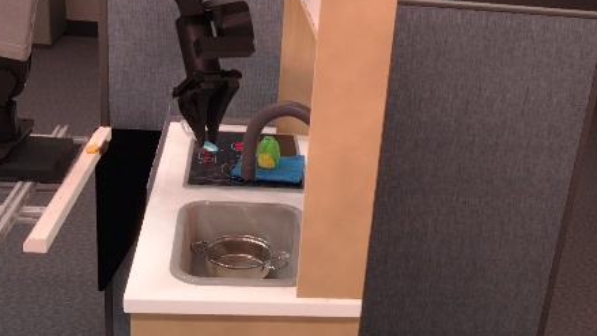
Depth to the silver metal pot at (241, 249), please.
115 centimeters

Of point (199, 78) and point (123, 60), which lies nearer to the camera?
point (199, 78)

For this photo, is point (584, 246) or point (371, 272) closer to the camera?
point (371, 272)

